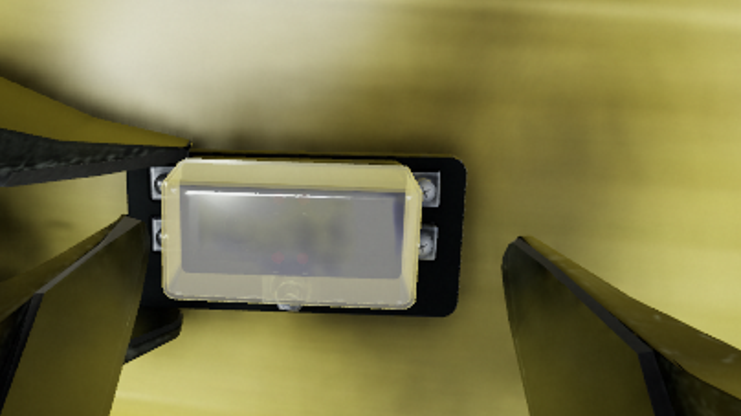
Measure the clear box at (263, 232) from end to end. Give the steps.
Actual size ≈ 6.5 cm
Edge pixels: (161, 229), (419, 238)
Apparent size = √((419 − 161)² + (238 − 229)²) = 258 px
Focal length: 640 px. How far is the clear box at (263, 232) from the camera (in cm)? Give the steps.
Distance = focal length × actual size ÷ apparent size = 640 × 6.5 ÷ 258 = 16.1 cm
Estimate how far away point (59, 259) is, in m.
0.12
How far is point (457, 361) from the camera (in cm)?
20.4
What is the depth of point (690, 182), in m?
0.19
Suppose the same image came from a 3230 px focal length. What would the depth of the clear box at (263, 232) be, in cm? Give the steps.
Distance = focal length × actual size ÷ apparent size = 3230 × 6.5 ÷ 258 = 81.4 cm
